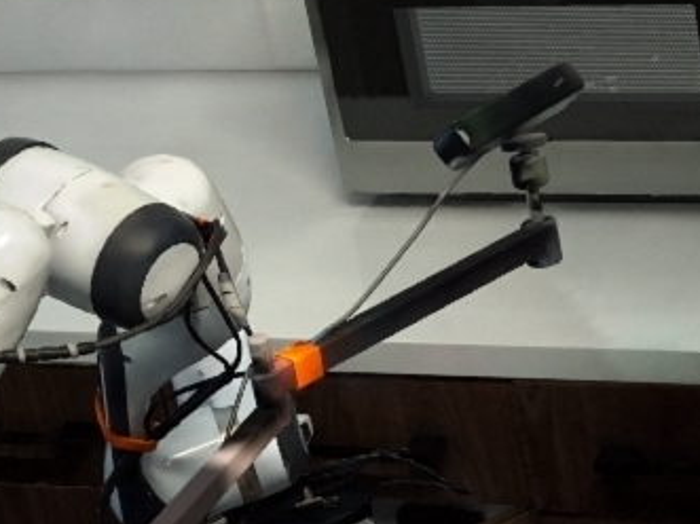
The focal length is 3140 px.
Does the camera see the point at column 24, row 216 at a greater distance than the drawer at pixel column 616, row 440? no
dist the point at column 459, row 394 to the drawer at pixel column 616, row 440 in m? ~0.16 m
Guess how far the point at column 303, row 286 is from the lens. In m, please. ~3.21 m
